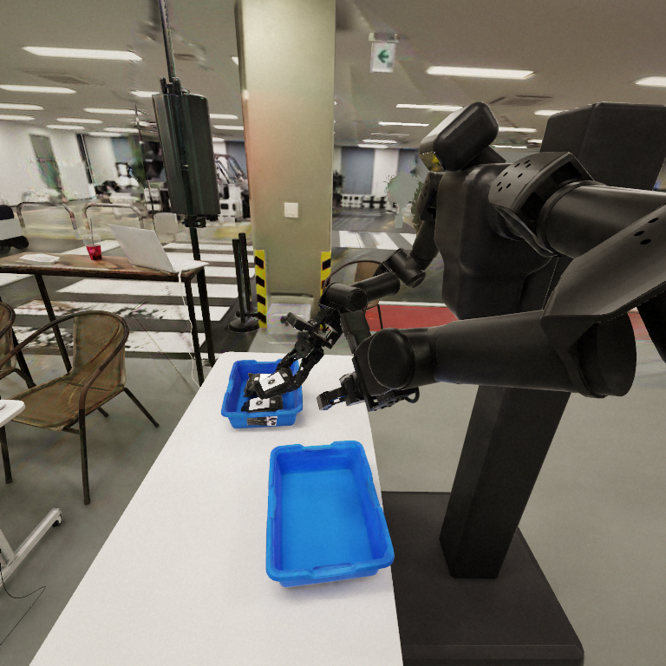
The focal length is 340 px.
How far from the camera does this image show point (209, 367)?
2791mm

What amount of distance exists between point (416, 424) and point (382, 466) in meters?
0.460

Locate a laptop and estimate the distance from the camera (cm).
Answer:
[145, 254], 184.2 cm

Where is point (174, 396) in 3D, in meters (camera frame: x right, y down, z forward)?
(-1.123, 0.452, 2.417)

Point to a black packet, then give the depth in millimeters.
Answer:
(266,388), 991 millimeters

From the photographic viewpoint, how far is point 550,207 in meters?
0.428

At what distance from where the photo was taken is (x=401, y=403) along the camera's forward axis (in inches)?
96.36

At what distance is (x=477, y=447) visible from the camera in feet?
3.212

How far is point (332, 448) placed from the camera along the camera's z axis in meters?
0.891

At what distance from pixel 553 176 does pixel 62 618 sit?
1033 millimetres

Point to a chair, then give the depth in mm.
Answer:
(97, 373), 1552 mm

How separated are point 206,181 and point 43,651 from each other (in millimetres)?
2417

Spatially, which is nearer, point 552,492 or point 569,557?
point 569,557

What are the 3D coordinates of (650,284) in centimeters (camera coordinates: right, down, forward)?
(19.8, -3.1, 21.2)

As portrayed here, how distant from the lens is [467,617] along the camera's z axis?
1.043m

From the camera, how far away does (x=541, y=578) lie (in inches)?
45.45

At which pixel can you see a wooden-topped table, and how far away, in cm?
[105,270], 188.4 cm

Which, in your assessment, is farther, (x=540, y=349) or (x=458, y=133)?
(x=458, y=133)

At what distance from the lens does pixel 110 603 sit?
2.009 ft

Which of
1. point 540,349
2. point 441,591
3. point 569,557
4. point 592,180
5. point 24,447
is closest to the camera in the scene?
point 540,349

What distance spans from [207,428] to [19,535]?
48.16 inches
